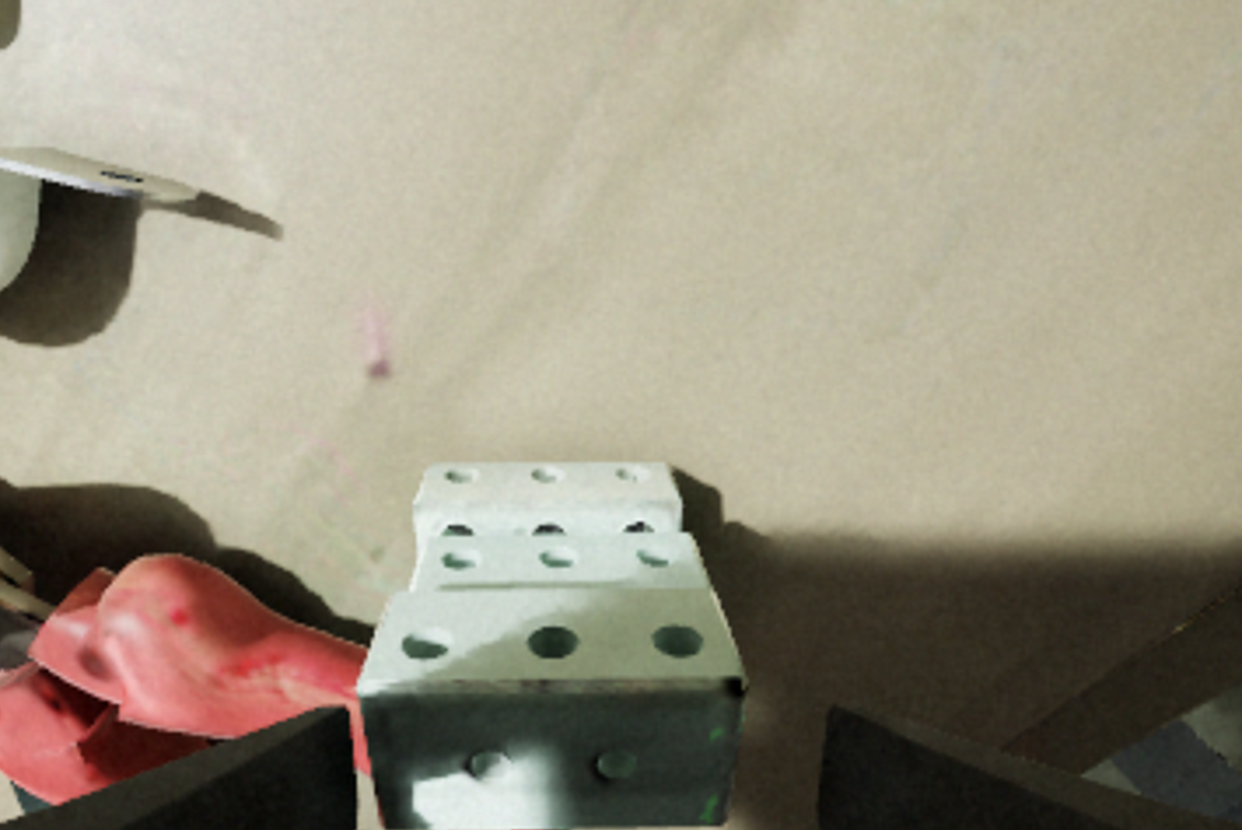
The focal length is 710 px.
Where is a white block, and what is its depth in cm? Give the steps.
Location: (481, 698)
Opposite edges: (360, 712), (744, 707)
Apparent span = √((744 − 360)² + (712 − 707)²) = 384 px
Real span ≈ 3.7 cm
Distance from the camera = focal length × real span / apparent span = 710 × 3.7 / 384 = 6.8 cm
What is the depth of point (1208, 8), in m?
0.08
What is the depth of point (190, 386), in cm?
10.4
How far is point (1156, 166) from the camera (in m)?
0.09
